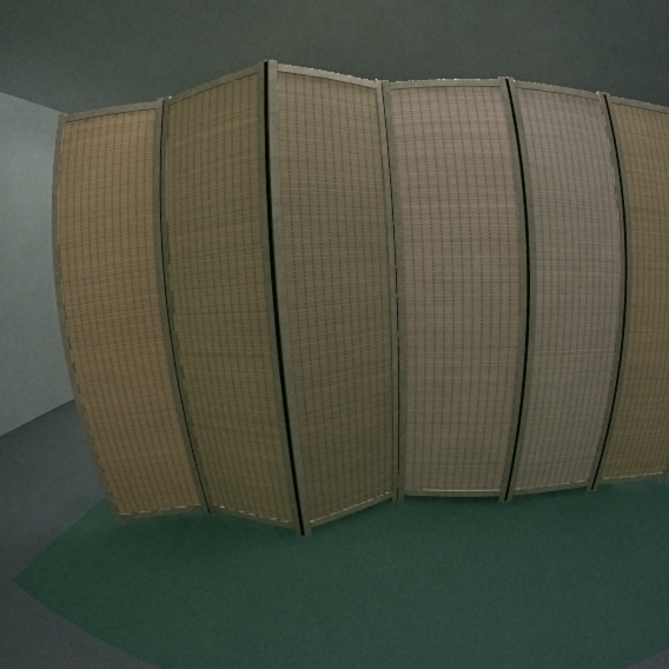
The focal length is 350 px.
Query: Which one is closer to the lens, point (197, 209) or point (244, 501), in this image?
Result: point (197, 209)
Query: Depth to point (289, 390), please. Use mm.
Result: about 1108 millimeters
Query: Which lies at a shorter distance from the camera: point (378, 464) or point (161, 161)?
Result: point (161, 161)
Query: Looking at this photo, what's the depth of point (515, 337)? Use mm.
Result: about 1163 millimeters
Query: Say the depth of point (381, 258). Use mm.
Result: about 1200 millimeters
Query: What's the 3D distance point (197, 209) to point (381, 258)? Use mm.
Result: about 661 millimeters
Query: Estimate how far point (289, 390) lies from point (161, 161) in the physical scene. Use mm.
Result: about 950 millimeters
